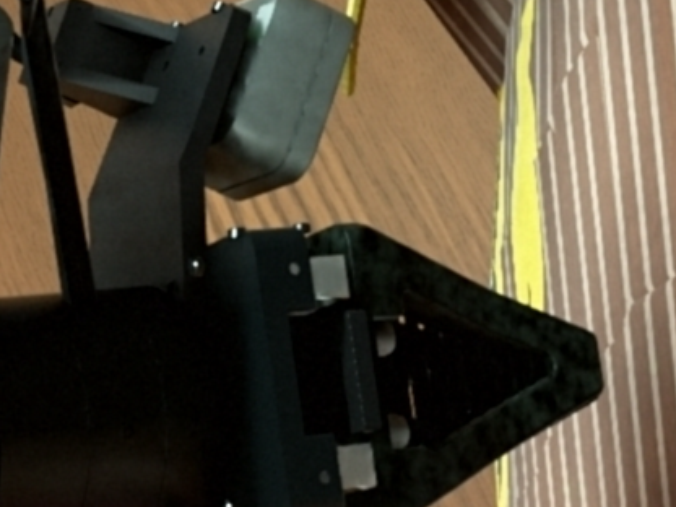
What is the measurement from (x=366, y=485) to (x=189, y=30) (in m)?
0.118

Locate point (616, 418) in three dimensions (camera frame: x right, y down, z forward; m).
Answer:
(0.077, 0.046, 0.964)

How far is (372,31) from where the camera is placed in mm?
1556

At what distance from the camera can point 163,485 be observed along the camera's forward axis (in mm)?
753

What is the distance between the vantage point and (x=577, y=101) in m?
0.991

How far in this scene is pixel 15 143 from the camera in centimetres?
149.1

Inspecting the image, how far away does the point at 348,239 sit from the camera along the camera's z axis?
0.761 metres

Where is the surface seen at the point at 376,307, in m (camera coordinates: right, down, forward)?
(0.008, 0.012, 0.761)

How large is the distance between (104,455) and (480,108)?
79.3 centimetres

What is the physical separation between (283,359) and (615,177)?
0.752 feet

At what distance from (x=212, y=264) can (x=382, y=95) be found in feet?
2.526

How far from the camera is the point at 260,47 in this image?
77.6 cm

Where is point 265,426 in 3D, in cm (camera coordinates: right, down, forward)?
(-1.5, 3.7, 74.2)

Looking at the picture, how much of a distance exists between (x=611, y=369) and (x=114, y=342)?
0.817 feet

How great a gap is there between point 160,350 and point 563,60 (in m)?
0.289

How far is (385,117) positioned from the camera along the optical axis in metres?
1.514

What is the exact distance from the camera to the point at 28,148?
58.64 inches

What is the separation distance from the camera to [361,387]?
0.748m
